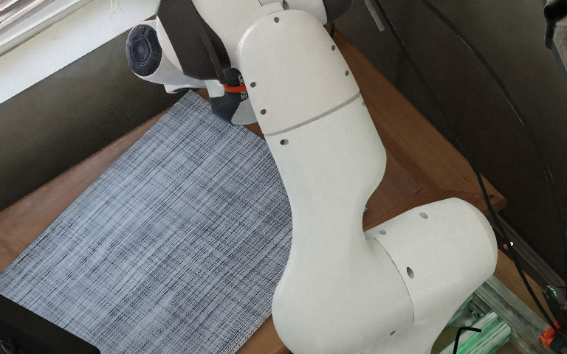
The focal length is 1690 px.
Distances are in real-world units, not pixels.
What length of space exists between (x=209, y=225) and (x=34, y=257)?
248 millimetres

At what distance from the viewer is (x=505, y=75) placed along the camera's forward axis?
2.760 meters

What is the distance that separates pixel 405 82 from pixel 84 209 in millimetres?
885

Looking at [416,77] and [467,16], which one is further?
[416,77]

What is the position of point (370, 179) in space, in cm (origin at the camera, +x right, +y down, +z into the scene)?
(8.8, 0.3, 171.6)

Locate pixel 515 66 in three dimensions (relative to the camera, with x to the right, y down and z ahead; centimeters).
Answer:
(37.3, -17.7, 271.5)

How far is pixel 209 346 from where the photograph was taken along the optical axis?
2.279 meters

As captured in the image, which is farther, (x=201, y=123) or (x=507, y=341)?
(x=201, y=123)

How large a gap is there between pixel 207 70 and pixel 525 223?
4.363 feet

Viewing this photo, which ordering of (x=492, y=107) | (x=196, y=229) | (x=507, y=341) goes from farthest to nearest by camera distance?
(x=492, y=107), (x=196, y=229), (x=507, y=341)

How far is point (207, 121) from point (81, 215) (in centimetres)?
23.8

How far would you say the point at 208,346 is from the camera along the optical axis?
2.279 metres

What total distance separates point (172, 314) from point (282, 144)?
2.099ft

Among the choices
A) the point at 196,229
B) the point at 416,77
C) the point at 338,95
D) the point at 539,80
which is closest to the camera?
the point at 338,95

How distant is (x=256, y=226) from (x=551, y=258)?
2.571 feet

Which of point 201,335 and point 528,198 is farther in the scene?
point 528,198

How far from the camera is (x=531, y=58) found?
2.658 meters

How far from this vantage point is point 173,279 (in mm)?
2336

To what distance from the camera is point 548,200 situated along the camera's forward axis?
9.410ft

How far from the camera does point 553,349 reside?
6.972 feet

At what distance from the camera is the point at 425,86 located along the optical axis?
1.926m

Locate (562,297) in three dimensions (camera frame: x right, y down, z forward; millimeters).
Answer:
(346, 150, 2100)

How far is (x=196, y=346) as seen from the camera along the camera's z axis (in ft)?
7.476
